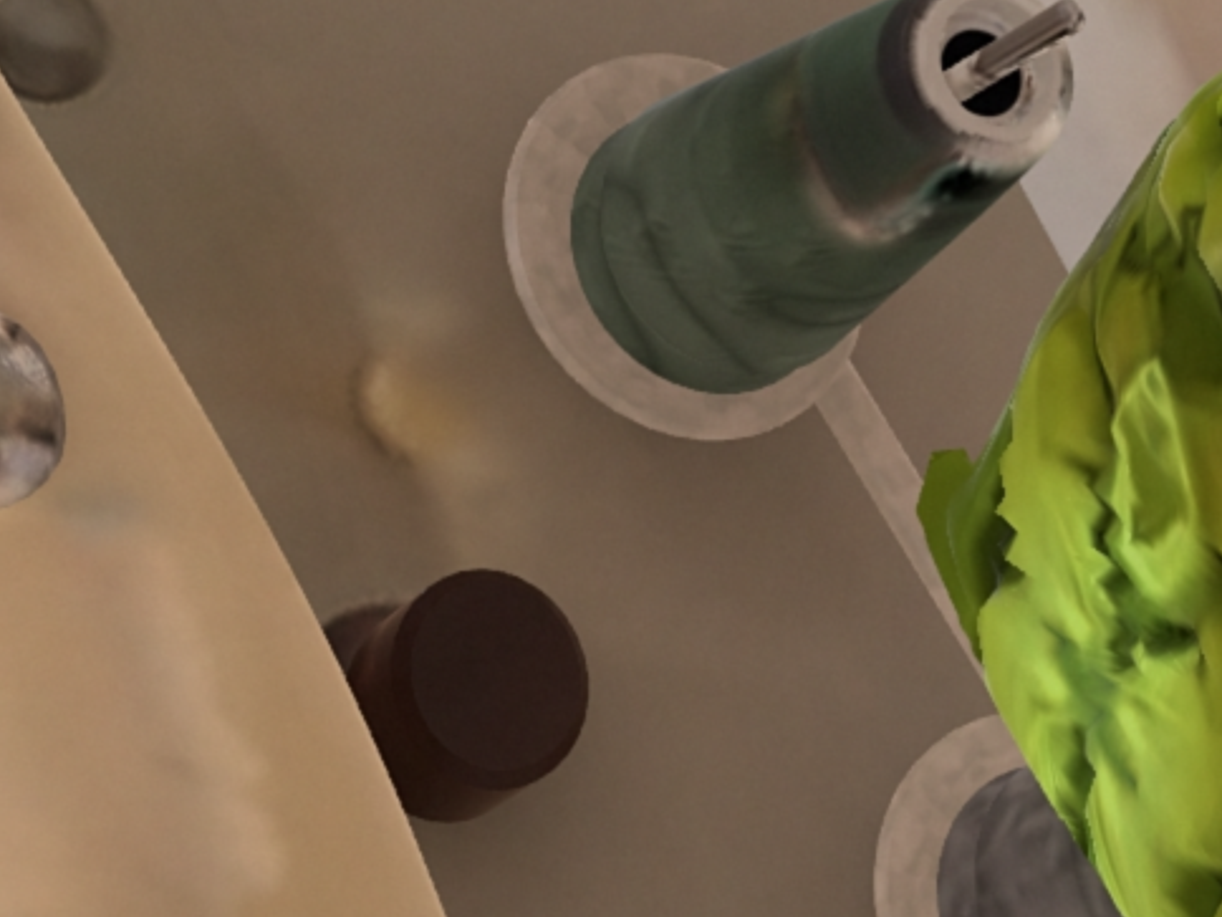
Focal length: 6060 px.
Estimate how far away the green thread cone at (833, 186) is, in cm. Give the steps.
Actual size ≈ 4.9 cm
Edges: (762, 55), (893, 295)
Size in pixels = √((893 - 762)² + (295 - 55)²) = 273 px
Depth = focal length × actual size / size in pixels = 6060 × 4.9 / 273 = 108.8 cm
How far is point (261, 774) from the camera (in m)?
0.84
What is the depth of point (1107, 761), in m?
0.86
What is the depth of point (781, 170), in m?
1.07
